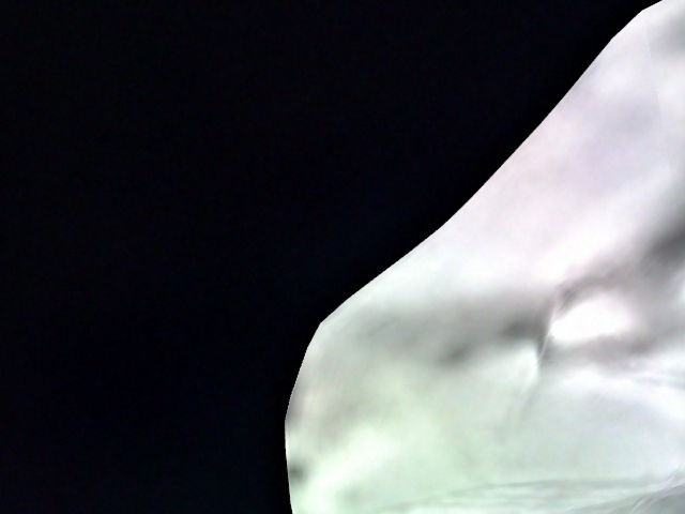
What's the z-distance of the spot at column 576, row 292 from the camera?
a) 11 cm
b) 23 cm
a
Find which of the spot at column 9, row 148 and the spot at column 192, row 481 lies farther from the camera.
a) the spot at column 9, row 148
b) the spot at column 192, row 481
b
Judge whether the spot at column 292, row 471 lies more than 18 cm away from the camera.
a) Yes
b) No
b
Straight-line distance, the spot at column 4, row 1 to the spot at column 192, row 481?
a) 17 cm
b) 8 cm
b
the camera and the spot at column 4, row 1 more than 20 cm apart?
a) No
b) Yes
a
